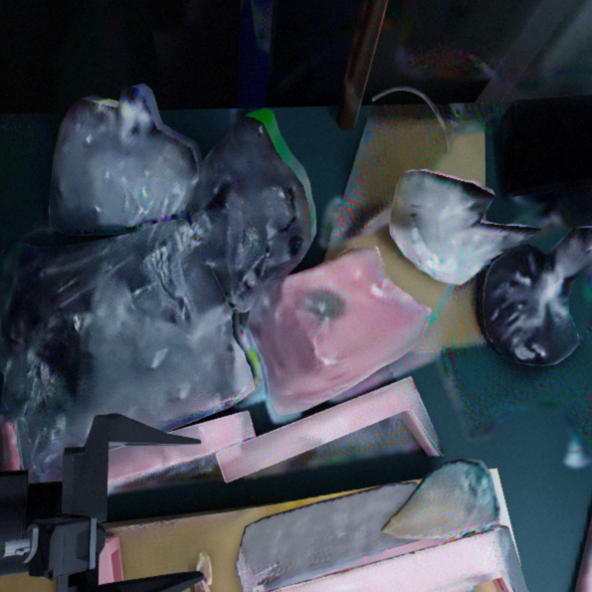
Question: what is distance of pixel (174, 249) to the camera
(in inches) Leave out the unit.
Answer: 21.8

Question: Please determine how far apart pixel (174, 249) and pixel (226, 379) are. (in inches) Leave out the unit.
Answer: 7.3

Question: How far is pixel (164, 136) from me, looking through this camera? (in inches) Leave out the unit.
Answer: 22.7

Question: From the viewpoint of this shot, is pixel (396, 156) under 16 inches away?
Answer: no

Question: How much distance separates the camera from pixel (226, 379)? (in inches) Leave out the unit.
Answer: 21.2

